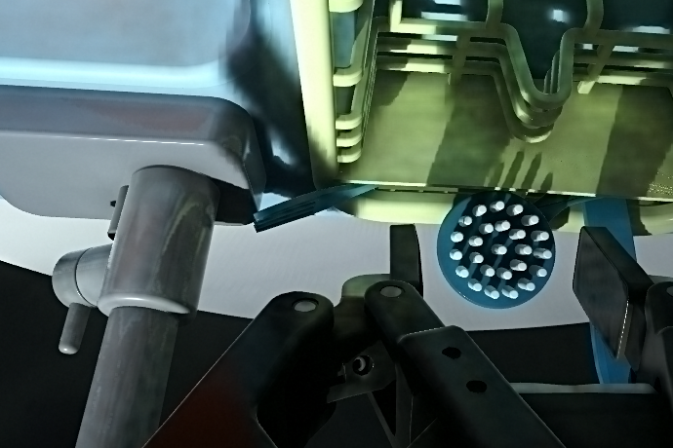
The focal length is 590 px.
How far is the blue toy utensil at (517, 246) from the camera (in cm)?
19.3
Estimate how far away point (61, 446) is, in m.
1.034
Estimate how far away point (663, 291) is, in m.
0.127
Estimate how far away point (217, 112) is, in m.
0.163
